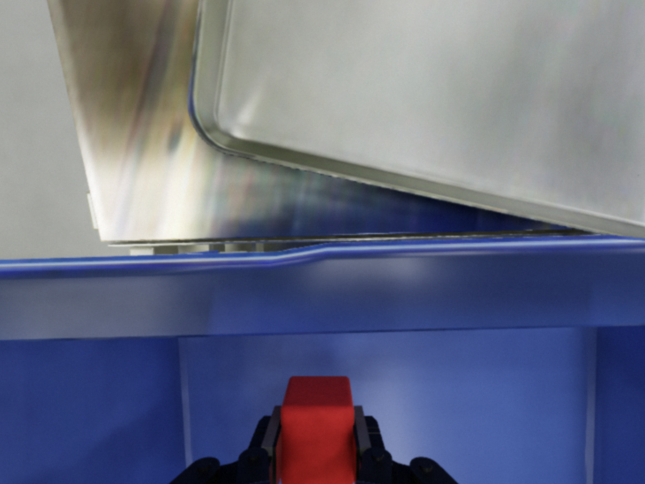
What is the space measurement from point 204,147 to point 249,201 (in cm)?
4.9

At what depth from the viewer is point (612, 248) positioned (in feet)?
0.256

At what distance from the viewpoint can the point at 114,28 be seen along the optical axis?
21.0cm

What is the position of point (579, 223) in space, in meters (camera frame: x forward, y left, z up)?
(0.210, -0.177, 0.013)

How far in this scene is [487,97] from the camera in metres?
0.209

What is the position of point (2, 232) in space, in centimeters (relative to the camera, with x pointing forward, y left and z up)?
(99.8, 101.0, 2.9)

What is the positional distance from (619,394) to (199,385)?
1.048ft

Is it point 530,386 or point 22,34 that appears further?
point 22,34

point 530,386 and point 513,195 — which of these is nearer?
point 513,195

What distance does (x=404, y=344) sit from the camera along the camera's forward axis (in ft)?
0.806

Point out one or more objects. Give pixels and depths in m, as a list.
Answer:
- red block (325, 404): 0.151 m

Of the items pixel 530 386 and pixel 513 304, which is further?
pixel 530 386

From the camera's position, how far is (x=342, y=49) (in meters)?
0.206

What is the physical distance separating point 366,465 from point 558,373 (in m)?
0.213

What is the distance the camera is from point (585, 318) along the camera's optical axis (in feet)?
0.257

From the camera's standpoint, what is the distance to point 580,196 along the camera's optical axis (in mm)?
220

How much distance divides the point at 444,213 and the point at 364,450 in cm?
16.4

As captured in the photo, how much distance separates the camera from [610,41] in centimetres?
20.1
